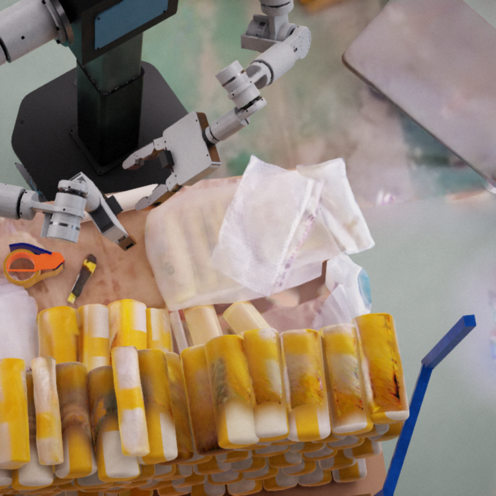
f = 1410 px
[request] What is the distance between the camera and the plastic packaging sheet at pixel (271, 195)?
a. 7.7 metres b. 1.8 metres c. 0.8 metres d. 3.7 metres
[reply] d
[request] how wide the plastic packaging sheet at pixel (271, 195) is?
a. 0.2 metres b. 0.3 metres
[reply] a
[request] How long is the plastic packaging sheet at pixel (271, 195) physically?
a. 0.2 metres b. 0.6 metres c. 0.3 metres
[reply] c
